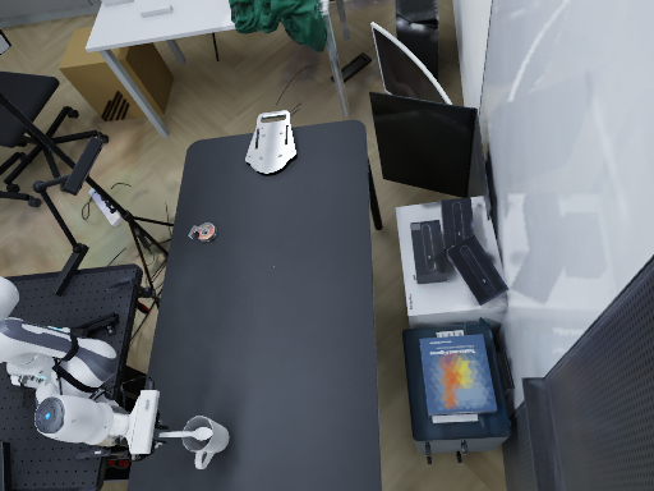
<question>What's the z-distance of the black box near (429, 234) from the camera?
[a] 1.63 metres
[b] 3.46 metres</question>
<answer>[a] 1.63 metres</answer>
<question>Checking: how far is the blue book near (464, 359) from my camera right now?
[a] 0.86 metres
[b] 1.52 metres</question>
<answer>[b] 1.52 metres</answer>
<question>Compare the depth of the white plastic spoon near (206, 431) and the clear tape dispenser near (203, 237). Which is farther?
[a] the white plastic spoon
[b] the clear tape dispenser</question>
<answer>[b] the clear tape dispenser</answer>
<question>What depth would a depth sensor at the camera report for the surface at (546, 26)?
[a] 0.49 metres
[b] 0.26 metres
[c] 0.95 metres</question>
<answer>[c] 0.95 metres</answer>
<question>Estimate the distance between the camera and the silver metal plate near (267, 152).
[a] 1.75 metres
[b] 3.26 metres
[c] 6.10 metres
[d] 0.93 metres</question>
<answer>[a] 1.75 metres</answer>
